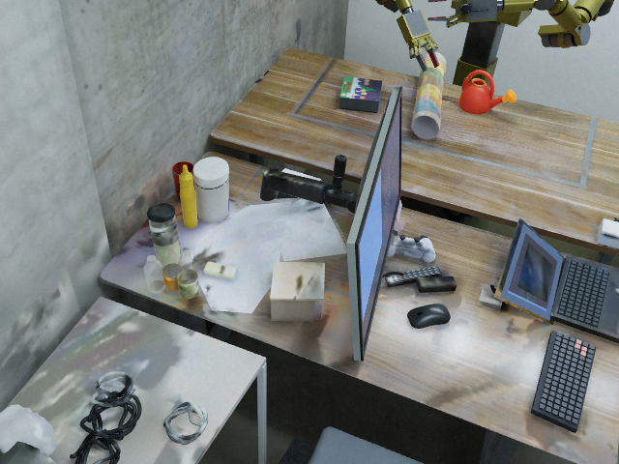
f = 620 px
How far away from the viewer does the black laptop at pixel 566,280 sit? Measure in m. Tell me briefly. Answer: It's 1.84 meters away.
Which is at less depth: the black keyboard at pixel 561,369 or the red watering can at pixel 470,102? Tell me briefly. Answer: The black keyboard sits closer.
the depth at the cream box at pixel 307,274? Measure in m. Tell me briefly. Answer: About 1.69 meters from the camera.
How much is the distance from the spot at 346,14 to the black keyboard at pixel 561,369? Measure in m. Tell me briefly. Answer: They're about 2.38 meters apart.
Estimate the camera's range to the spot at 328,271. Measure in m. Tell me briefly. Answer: Maybe 1.84 meters.
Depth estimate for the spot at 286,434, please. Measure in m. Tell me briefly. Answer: About 2.34 meters.
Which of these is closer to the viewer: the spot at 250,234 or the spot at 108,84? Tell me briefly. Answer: Closer: the spot at 108,84
